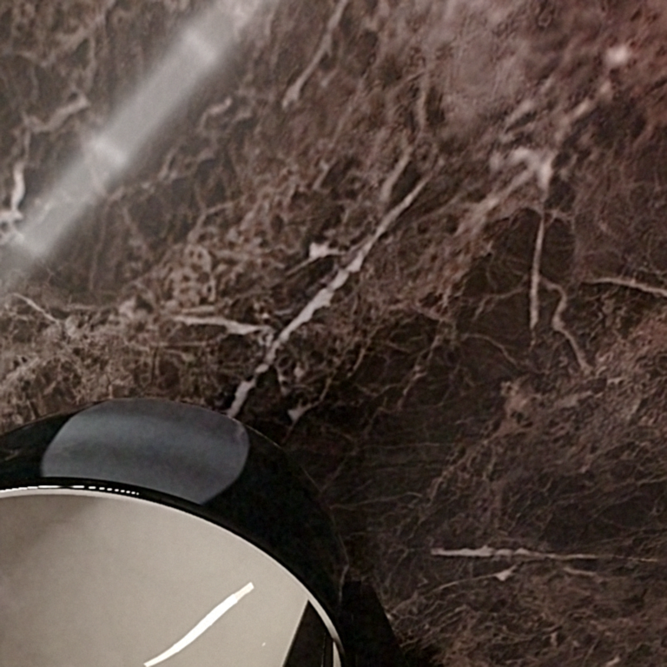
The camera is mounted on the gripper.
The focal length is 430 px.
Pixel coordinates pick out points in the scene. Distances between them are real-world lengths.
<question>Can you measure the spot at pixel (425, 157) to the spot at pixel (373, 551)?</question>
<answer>18.4 cm</answer>
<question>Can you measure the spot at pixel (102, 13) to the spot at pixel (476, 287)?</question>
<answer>16.6 cm</answer>
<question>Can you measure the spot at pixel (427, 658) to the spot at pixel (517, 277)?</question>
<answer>21.3 cm</answer>
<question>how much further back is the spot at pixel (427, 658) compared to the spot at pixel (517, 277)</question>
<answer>6.3 cm</answer>
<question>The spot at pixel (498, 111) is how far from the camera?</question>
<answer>15.5 cm</answer>
